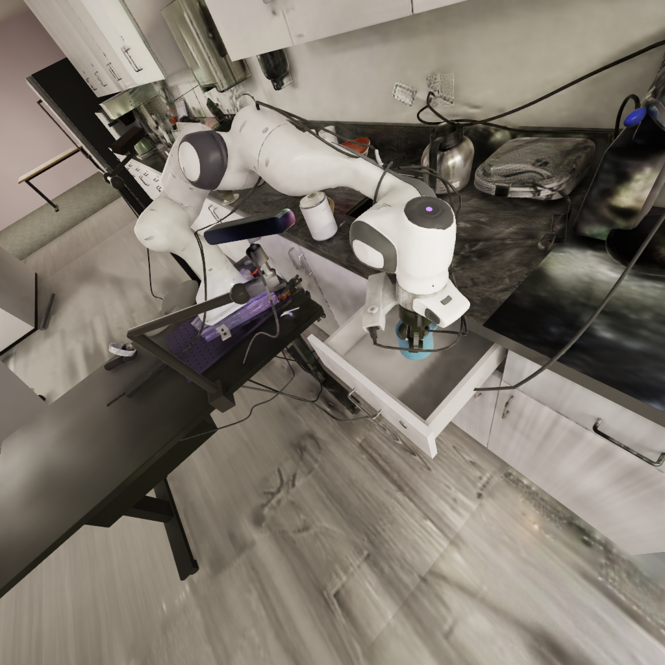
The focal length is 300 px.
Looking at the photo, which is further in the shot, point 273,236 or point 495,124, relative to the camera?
point 273,236

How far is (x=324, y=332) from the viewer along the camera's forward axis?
1.957 metres

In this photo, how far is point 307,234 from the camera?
43.46 inches

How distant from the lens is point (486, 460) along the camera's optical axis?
1243 mm

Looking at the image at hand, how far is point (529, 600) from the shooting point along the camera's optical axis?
973 mm

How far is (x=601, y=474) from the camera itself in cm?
71.7

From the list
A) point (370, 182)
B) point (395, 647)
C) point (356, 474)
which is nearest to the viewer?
point (370, 182)

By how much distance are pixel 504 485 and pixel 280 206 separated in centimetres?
146.3

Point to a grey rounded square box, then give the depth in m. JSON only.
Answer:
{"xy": [525, 178], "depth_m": 0.798}

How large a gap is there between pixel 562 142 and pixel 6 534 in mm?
1897

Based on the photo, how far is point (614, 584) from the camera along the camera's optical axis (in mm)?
936

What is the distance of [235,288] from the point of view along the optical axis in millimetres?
539

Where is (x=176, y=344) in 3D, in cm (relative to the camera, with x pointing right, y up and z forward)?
(-59.4, -4.6, 114.3)

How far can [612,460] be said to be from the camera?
0.652 m

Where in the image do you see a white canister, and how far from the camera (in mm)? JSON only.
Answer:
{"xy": [325, 229], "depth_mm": 1010}

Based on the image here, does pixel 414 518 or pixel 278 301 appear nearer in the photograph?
pixel 278 301

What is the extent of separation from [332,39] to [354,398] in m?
1.513

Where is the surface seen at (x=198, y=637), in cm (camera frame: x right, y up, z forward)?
(-53.3, -121.1, 119.5)

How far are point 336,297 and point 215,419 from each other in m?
1.115
